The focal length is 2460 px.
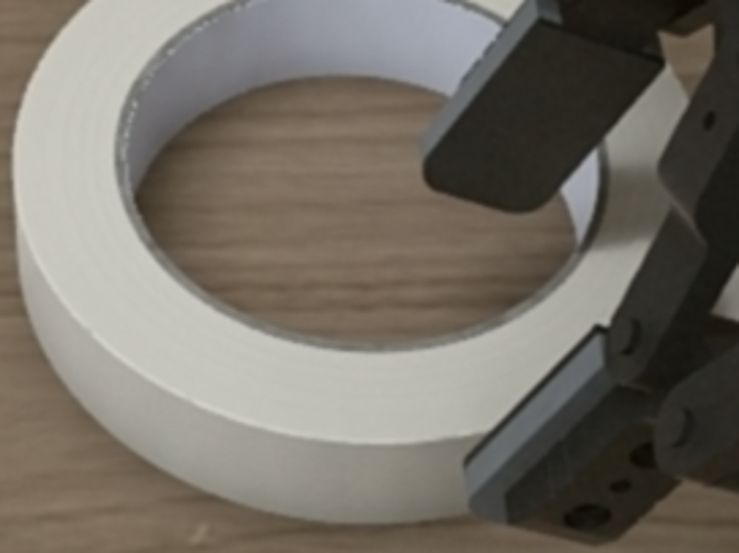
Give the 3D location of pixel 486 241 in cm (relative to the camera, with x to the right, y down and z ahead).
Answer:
(2.0, -0.6, 43.4)

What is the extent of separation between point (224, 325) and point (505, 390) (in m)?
0.045

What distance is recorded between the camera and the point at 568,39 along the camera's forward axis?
0.360 metres

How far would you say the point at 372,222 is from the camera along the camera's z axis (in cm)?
43.5

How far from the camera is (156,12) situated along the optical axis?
16.92 inches

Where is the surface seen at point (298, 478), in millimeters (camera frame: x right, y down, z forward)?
(-11, 32, 386)

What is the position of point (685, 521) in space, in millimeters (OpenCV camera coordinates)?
(51, 39, 401)

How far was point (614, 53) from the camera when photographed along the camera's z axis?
36.3 centimetres

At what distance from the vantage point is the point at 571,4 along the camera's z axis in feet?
1.177

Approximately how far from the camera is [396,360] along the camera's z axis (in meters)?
0.387

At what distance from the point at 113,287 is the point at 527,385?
0.221ft

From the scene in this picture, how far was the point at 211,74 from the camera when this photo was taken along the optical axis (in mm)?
441

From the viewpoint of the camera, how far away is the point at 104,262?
0.394 meters

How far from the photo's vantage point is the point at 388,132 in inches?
17.63
